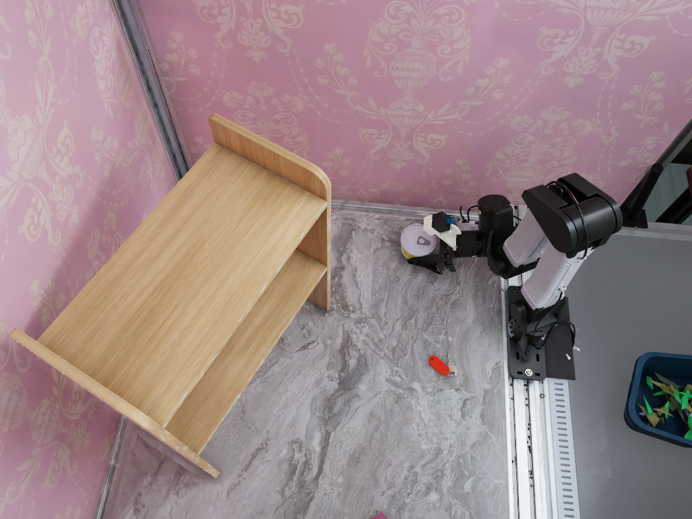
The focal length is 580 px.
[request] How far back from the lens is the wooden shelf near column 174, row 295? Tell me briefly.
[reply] 76.4 cm.
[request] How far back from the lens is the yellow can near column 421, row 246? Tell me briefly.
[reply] 121.0 cm.
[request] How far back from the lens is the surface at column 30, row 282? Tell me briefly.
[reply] 75.9 cm.
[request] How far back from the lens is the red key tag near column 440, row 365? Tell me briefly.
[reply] 116.1 cm.
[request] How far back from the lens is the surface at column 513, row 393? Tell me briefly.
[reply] 114.6 cm.
